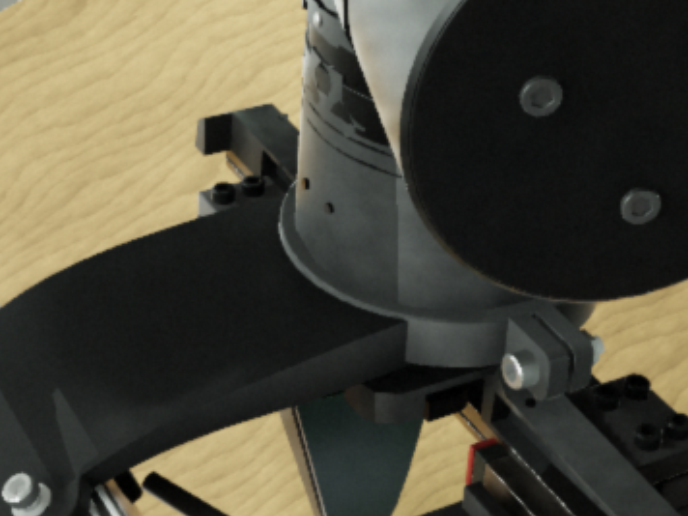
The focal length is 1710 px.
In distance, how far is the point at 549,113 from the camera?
8.49 inches

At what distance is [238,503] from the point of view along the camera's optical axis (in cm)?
44.6

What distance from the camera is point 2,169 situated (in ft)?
1.668

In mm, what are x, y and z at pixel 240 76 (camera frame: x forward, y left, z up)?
(517, 31, 54)

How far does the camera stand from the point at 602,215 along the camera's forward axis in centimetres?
22.8

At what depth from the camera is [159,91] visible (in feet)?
1.697

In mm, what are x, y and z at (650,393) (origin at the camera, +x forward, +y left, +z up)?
(322, -58, -26)

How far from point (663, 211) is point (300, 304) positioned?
0.095m

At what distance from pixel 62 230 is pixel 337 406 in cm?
14.1

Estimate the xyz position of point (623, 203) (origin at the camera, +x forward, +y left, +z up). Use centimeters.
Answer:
(22.6, -3.7, 0.7)

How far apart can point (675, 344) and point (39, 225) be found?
183 mm

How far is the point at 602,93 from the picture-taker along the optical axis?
217 millimetres

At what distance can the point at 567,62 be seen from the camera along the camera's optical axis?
0.213 meters

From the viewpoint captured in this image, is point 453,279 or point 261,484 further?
point 261,484

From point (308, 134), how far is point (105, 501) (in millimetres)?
74

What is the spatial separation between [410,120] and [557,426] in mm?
110

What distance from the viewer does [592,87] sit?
0.709ft

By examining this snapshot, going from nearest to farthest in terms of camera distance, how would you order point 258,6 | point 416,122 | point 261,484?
1. point 416,122
2. point 261,484
3. point 258,6

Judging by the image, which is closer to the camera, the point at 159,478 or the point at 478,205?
the point at 478,205

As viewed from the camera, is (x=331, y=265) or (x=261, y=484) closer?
(x=331, y=265)

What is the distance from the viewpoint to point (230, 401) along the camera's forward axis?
0.957 feet

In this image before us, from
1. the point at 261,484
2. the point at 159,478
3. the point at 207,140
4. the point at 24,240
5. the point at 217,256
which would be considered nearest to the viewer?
the point at 159,478

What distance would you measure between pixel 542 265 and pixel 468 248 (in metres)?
0.011
